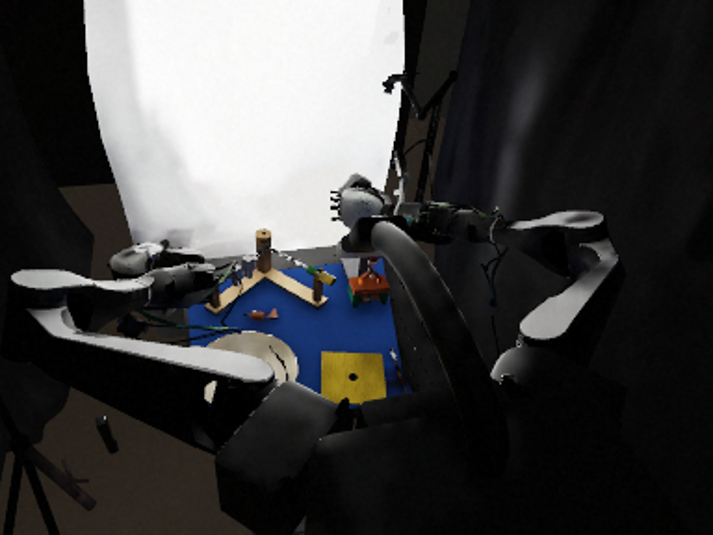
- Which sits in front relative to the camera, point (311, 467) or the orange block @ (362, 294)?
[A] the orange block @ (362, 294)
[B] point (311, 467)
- [B] point (311, 467)
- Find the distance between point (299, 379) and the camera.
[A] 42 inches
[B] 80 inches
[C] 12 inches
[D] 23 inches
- [A] 42 inches
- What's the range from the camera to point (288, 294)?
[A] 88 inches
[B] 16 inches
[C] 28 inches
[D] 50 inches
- [D] 50 inches
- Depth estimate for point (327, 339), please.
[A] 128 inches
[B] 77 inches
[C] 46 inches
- [C] 46 inches
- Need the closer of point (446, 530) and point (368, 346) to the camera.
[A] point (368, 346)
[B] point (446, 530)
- [B] point (446, 530)
